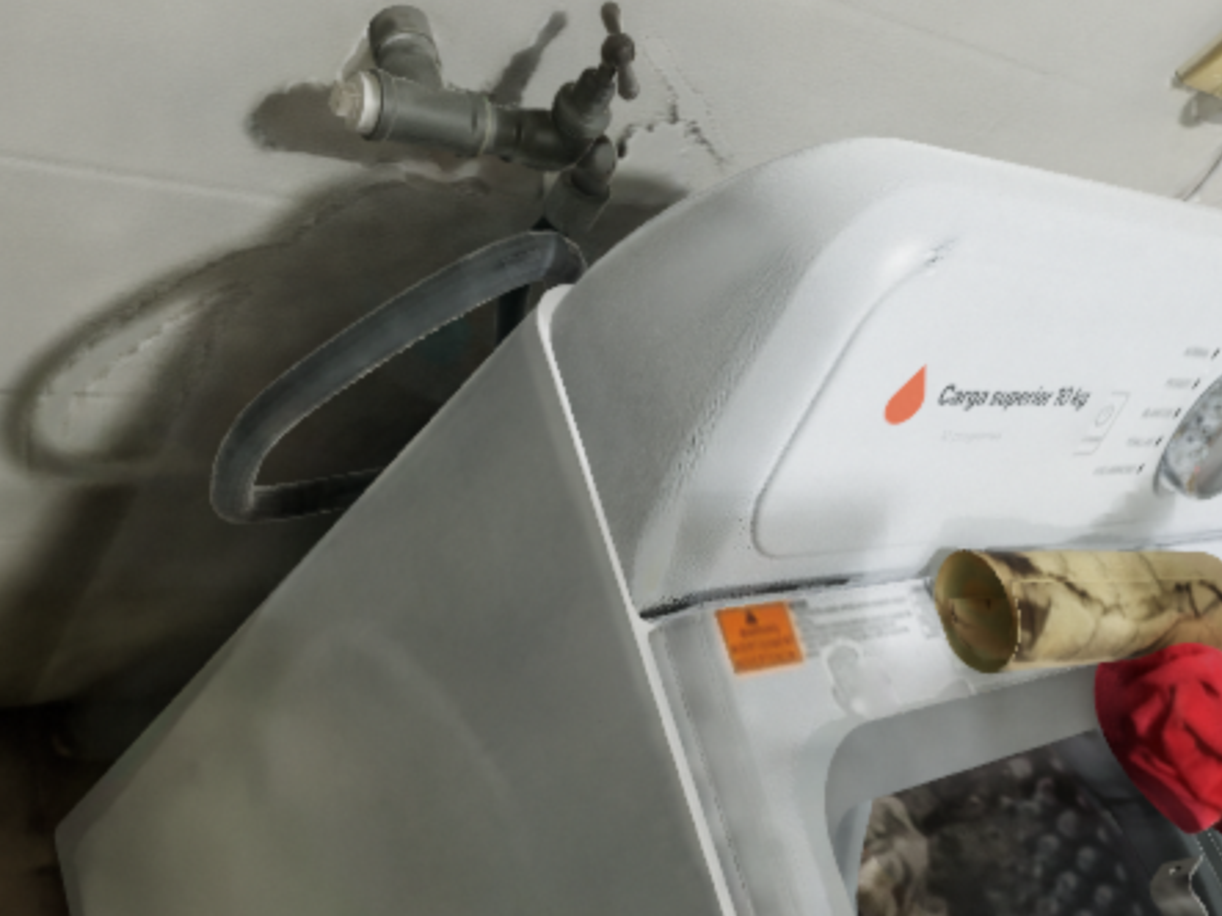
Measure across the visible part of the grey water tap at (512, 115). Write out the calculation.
Physical span ≈ 12.1 cm
Edges: (369, 48), (617, 165)
Span in pixels = √((617 - 369)² + (165 - 48)²) = 274 px
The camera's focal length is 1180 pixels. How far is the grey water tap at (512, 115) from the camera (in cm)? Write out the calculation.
Depth = focal length × physical span / span in pixels = 1180 × 12.1 / 274 = 52.1 cm
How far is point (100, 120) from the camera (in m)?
0.519
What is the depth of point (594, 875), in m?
0.446
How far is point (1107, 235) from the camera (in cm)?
41.6
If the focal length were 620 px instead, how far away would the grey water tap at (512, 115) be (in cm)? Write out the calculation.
Depth = focal length × physical span / span in pixels = 620 × 12.1 / 274 = 27.4 cm
